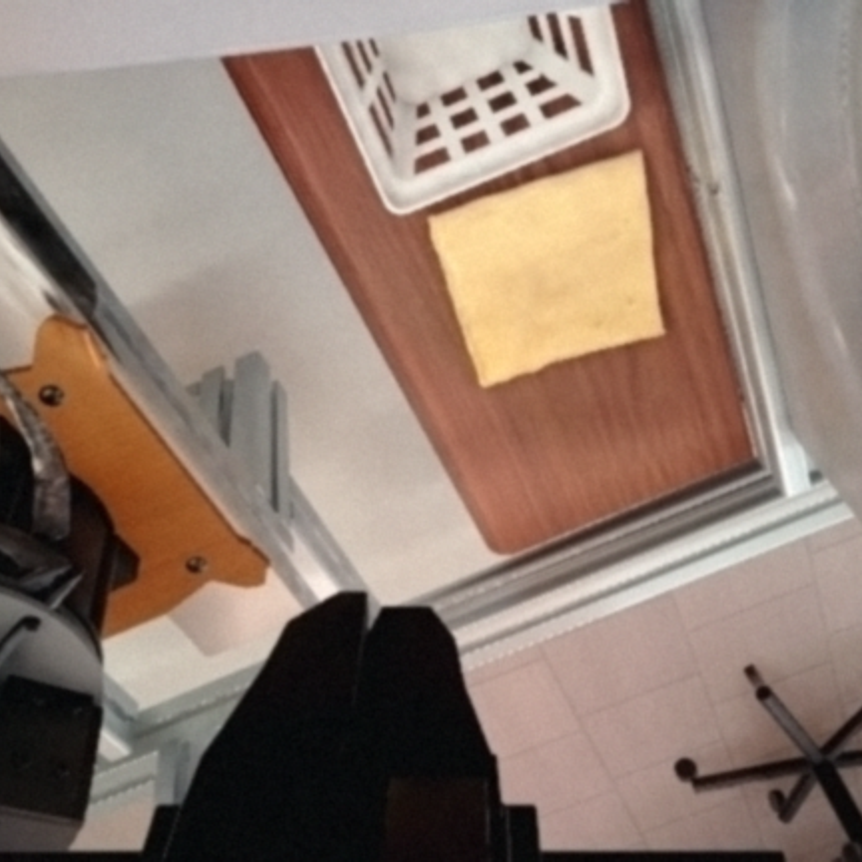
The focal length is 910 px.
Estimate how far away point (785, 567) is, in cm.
195.1
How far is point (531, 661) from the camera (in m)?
2.00
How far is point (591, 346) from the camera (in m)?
0.48
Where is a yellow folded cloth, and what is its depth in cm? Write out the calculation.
Pixel: (535, 312)
Edge pixels: (453, 301), (652, 241)
Apparent size = sqrt((652 - 453)^2 + (301 - 241)^2) = 208 px
True size ≈ 10.1 cm
Distance = focal length * true size / apparent size = 910 * 10.1 / 208 = 44.2 cm
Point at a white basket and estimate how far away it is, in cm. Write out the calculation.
Pixel: (416, 66)
Edge pixels: (351, 131), (624, 73)
Apparent size = sqrt((624 - 351)^2 + (131 - 73)^2) = 279 px
True size ≈ 10.6 cm
Distance = focal length * true size / apparent size = 910 * 10.6 / 279 = 34.6 cm
